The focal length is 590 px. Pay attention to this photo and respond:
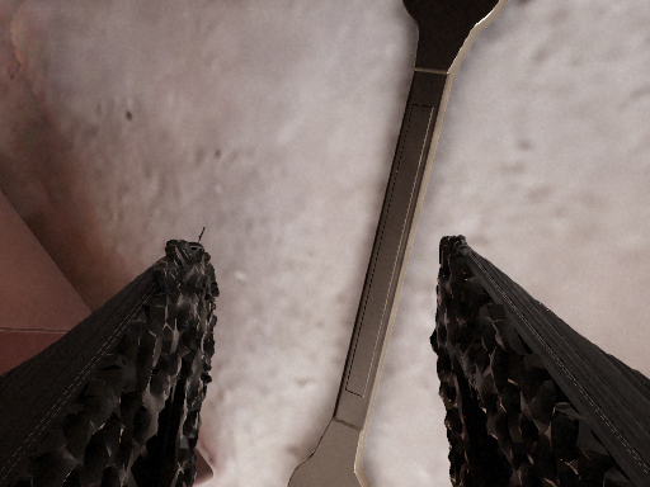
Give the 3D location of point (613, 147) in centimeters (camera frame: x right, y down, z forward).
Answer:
(7.3, -2.4, 14.8)

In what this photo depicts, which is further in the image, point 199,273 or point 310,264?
point 310,264

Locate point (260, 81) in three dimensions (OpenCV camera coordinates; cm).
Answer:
(-2.1, -5.4, 19.6)

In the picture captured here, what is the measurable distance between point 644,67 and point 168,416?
138 millimetres

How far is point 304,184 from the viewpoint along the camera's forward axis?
0.616 ft

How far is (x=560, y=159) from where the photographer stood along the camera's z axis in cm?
15.4

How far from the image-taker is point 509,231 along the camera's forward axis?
160mm

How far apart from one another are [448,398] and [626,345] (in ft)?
0.27

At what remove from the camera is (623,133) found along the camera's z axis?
0.15m

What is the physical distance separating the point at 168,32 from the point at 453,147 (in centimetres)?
11.8

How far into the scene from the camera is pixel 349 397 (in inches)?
6.84

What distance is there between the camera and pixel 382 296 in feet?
0.55

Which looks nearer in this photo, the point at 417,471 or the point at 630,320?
the point at 630,320

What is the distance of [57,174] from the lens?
0.24m

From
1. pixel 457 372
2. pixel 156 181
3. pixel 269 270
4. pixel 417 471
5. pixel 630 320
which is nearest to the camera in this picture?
pixel 457 372

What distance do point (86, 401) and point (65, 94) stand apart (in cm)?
22.0

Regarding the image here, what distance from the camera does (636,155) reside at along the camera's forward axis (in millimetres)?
145

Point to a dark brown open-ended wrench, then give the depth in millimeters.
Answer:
(394,231), 167 millimeters
